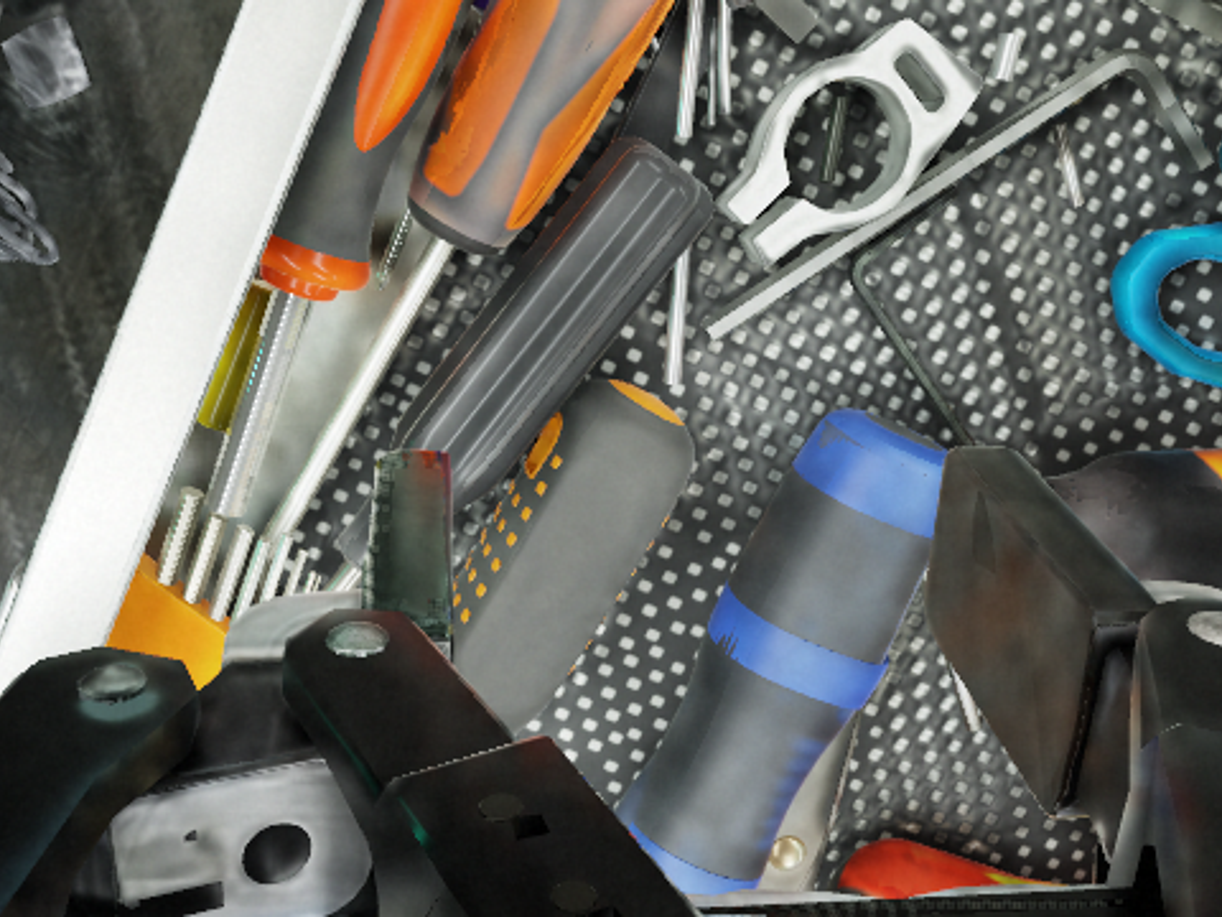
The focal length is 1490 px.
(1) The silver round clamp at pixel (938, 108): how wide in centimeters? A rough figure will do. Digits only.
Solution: 3
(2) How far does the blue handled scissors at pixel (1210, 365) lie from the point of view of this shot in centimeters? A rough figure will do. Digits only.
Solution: 32
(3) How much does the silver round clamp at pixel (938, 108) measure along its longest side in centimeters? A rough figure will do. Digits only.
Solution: 5
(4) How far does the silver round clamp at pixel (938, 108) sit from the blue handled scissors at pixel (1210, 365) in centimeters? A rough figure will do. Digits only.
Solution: 8
